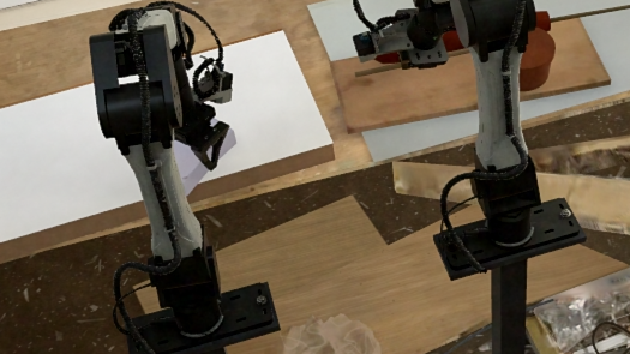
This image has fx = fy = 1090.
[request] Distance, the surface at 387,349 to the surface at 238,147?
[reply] I'd say 74 cm.
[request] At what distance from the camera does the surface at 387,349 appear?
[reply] It's 230 cm away.
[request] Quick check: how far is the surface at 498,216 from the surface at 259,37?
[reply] The distance is about 61 cm.
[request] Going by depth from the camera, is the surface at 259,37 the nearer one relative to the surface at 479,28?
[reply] Nope.
